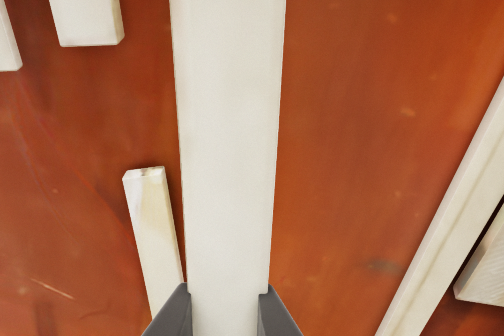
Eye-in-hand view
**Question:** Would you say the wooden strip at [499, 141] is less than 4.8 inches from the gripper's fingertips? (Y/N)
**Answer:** Y

